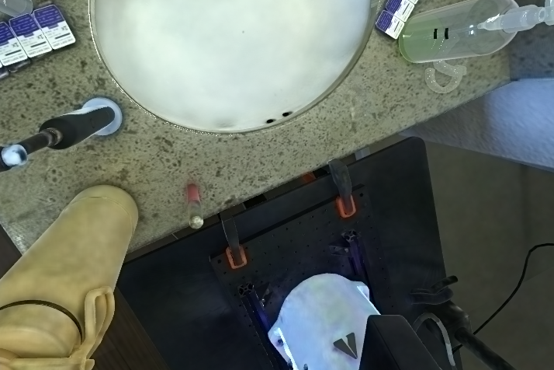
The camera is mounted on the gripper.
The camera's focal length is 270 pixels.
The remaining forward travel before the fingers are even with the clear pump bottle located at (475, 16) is 11.6 inches.
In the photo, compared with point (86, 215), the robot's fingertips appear lower.
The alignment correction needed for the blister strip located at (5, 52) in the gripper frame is 10.4 inches to the left and 3.5 inches up.
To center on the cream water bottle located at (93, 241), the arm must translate left.
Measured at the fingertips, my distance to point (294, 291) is 16.7 inches.
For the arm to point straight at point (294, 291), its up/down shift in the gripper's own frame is 10.8 inches down.
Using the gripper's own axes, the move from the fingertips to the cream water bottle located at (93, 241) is 5.1 inches to the left, 3.8 inches down and 6.8 inches forward.
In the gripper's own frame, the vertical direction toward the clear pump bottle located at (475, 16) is up.
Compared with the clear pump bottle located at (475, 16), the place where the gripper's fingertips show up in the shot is lower.
